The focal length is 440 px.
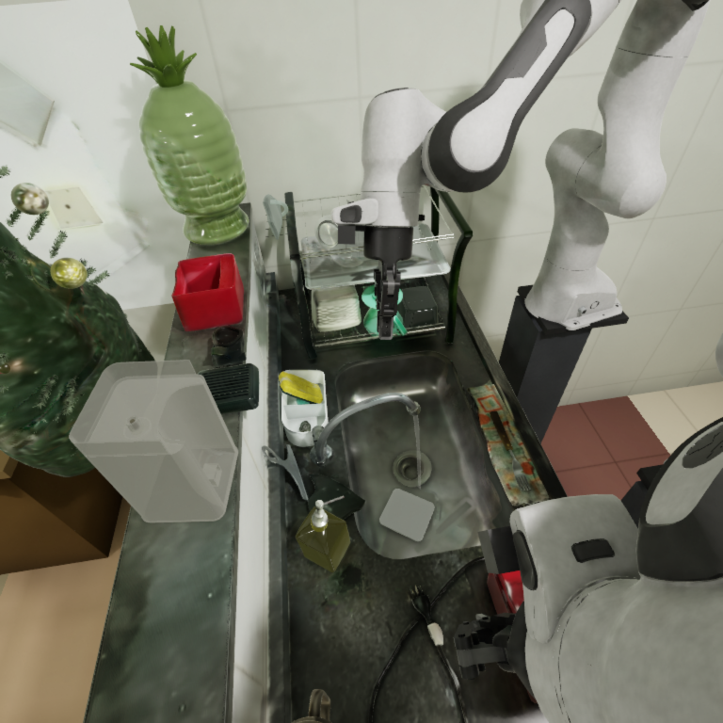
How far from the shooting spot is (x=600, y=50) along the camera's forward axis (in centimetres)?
107.2

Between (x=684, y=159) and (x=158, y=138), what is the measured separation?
145.2 centimetres

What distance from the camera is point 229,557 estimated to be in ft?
1.79

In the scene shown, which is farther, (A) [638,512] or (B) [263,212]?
(B) [263,212]

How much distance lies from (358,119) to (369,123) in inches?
22.70

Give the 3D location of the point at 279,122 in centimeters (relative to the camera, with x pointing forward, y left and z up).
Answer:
(107.9, 20.2, 58.7)

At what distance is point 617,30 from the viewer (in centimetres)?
104.8

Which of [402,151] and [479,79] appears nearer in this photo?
[402,151]

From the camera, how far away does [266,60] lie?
986mm

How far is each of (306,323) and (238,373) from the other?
16.38 inches

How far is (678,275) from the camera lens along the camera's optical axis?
1654mm

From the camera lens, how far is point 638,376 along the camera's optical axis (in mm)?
2087

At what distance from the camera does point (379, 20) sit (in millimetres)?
964

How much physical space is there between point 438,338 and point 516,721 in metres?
0.83

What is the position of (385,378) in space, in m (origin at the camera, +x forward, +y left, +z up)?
(1.253, -0.068, -0.050)

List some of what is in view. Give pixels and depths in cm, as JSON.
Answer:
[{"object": "translucent plastic container", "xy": [161, 468], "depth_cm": 48.2}, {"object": "green pineapple-shaped container", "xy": [202, 181], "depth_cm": 92.8}, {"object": "light grey lid", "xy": [399, 506], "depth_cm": 104.2}, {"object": "black power cord", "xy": [419, 602], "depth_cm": 75.3}, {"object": "red container", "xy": [200, 286], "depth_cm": 90.2}, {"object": "steel sink", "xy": [419, 371], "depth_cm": 125.3}]

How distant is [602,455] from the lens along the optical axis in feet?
6.48

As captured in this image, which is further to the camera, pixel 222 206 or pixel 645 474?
pixel 222 206
